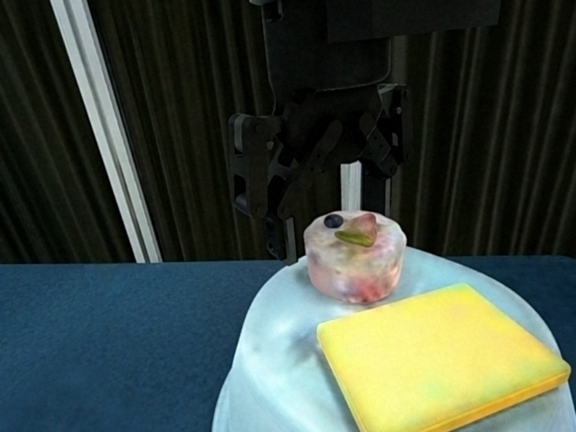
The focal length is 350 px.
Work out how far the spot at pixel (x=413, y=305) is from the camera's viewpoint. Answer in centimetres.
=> 21.1 centimetres
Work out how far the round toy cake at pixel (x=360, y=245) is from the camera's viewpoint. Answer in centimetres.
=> 22.5 centimetres
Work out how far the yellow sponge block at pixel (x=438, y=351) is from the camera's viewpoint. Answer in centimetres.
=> 18.2 centimetres
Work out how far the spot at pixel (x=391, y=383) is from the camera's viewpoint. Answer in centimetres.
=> 16.8 centimetres
